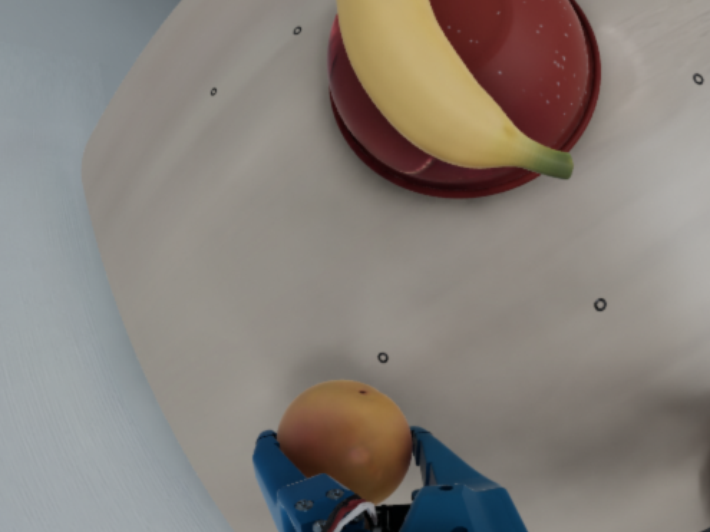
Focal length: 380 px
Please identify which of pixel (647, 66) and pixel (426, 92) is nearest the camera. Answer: That's pixel (426, 92).
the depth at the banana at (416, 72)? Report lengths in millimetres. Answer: It's 117 mm away.
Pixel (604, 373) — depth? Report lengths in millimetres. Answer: I'd estimate 173 mm.
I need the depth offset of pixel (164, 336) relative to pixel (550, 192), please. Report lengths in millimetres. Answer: About 156 mm further away.
